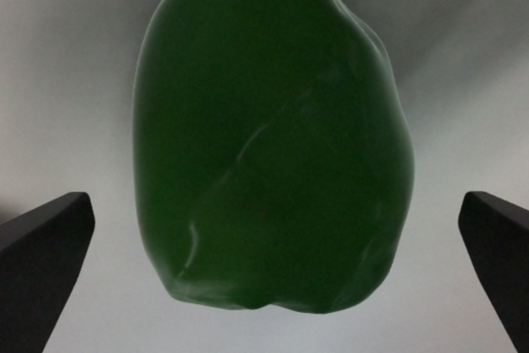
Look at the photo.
(1) Point 476,336 — how far ahead of the fingertips along the approach axis?
Solution: roughly 118 mm
(2) If I wanted my jaws lined up with point 476,336, how far would I slide sideways?
Solution: 145 mm to the right
(3) wrist cam says up or down from the gripper axis for point 476,336?
Solution: down
